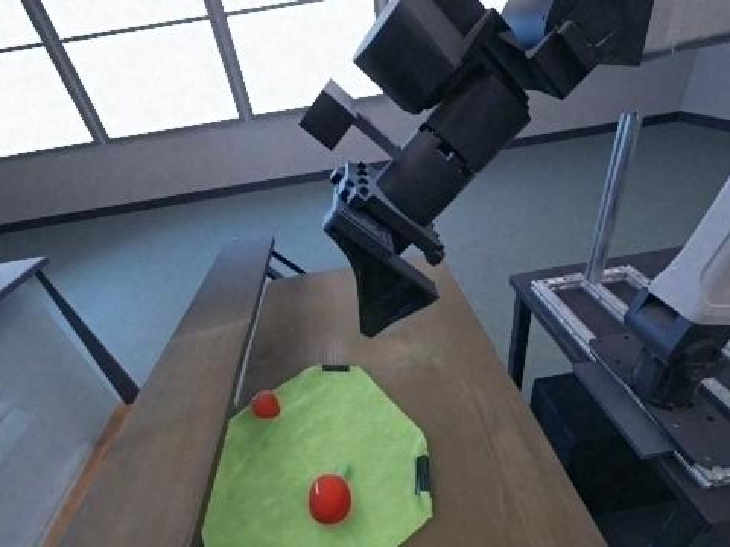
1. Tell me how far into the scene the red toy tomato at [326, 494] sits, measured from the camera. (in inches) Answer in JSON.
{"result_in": 15.9}
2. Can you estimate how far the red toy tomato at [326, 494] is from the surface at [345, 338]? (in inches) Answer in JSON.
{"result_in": 12.3}
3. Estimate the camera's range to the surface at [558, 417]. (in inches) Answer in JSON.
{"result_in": 29.8}
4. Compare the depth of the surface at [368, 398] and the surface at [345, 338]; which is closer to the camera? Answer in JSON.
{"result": "surface at [368, 398]"}
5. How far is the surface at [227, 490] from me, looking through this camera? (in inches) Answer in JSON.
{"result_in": 18.7}
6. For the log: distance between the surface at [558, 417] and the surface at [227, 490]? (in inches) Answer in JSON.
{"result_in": 25.6}
